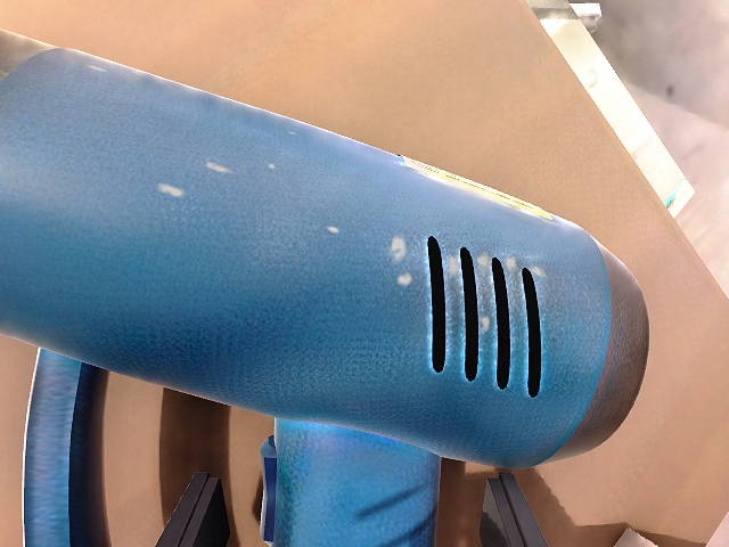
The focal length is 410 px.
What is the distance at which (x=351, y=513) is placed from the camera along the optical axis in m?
0.10

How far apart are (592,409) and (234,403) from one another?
0.08m

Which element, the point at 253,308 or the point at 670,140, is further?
the point at 670,140

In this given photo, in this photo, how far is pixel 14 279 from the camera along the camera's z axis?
71 millimetres

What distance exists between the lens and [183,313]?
7.6 centimetres

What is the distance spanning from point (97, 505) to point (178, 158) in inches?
3.41

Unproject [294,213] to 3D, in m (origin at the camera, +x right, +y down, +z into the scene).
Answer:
(-0.014, -0.012, 0.079)

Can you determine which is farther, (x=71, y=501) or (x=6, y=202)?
(x=71, y=501)

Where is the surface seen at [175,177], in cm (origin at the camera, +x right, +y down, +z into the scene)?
(-3.4, -1.8, 7.4)

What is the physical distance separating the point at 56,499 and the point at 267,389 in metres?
0.05

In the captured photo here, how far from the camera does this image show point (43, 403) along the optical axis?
0.291 feet

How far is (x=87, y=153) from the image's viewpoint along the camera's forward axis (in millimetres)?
71

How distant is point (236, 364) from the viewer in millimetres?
81

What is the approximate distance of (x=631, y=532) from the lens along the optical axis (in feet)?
0.57

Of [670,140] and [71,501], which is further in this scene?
[670,140]

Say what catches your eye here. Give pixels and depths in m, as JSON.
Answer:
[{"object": "blue heat gun", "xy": [501, 351], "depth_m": 0.088}]

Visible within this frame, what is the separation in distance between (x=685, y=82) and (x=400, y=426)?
5.625ft

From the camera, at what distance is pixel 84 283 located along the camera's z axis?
0.07 meters
